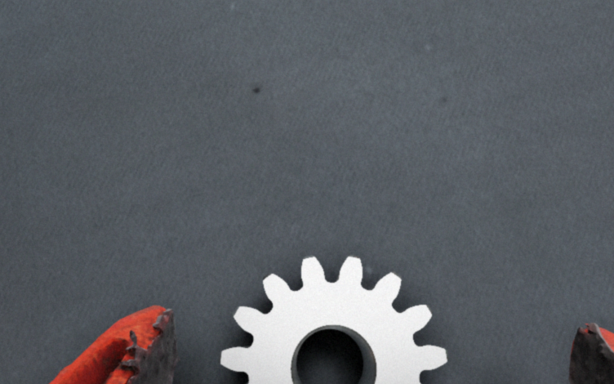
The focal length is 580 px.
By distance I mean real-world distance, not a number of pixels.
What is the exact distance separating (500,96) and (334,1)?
50 millimetres

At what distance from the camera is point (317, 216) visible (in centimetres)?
13.9

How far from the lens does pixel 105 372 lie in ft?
0.28

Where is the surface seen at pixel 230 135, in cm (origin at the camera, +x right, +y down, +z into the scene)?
(-1.9, -1.4, 14.4)

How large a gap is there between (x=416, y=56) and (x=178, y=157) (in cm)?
6.5

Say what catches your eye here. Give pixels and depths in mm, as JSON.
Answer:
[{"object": "silver planetary gear", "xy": [371, 319], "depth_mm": 108}]

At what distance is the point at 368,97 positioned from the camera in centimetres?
14.6

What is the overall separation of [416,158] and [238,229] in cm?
4.6

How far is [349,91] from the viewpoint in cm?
14.7

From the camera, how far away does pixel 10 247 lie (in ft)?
0.45

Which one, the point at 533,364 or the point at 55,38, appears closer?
the point at 533,364

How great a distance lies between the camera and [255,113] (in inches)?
5.72

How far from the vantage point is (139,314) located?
0.09 meters

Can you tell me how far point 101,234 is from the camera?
0.14 metres

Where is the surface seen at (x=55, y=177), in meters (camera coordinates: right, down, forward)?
(-0.061, -0.003, 0.142)

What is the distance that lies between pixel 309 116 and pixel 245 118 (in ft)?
0.05
